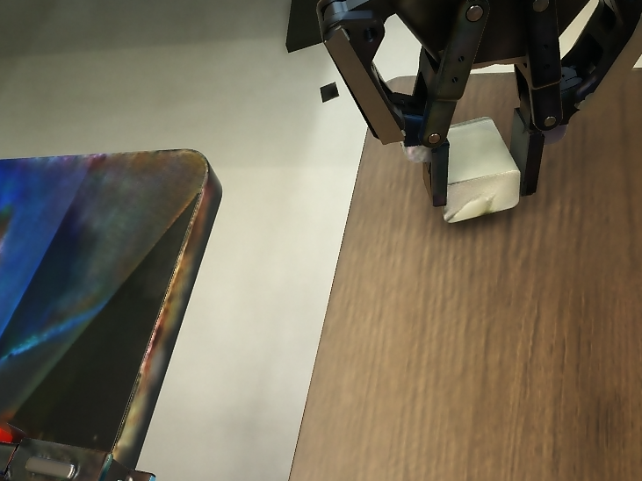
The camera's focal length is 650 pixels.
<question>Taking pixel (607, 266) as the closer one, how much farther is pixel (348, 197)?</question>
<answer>98.0 centimeters.</answer>
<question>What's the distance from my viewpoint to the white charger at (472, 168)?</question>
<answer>31.1 centimeters.</answer>
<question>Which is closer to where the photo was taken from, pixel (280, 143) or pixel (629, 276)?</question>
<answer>Pixel (629, 276).</answer>
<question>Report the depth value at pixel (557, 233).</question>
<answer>32.0 centimeters.</answer>
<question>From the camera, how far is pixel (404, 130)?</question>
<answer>28.3 centimeters.</answer>
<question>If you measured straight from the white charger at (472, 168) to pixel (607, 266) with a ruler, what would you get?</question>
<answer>7.7 centimeters.</answer>
